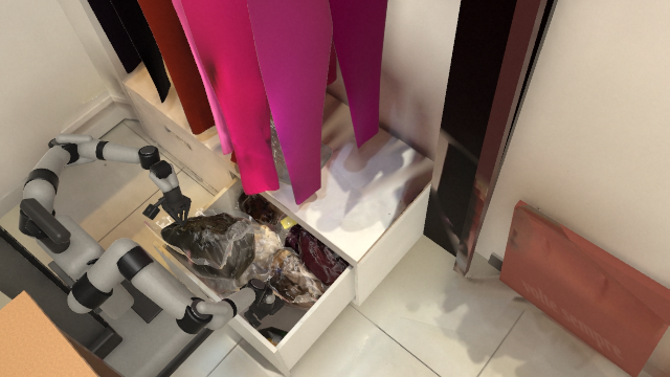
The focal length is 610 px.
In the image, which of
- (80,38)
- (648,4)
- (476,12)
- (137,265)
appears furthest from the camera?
(80,38)

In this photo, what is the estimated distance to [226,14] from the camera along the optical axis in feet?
4.854

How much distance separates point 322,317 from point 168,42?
107.1 centimetres

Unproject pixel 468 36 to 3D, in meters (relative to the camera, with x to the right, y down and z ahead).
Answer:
(0.336, -0.383, 1.534)

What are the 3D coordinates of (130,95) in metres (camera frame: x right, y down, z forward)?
(-0.857, -0.388, 2.554)

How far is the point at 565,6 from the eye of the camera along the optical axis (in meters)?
1.365

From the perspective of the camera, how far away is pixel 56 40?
7.874 feet

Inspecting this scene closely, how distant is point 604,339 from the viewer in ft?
7.039

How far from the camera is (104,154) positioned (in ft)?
6.458

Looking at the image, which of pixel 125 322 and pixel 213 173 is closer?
pixel 125 322

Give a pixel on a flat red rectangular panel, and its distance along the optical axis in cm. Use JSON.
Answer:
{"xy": [606, 318], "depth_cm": 204.6}

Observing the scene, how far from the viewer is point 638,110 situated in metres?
1.427

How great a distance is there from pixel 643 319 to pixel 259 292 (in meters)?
1.210

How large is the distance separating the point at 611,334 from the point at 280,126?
1.357 m

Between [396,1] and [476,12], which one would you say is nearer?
[476,12]

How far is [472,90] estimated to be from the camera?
1669mm

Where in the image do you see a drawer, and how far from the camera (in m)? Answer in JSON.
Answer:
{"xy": [221, 175], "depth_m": 2.435}

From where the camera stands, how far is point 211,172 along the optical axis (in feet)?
8.207

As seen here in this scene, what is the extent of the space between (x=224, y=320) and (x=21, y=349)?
0.581 m
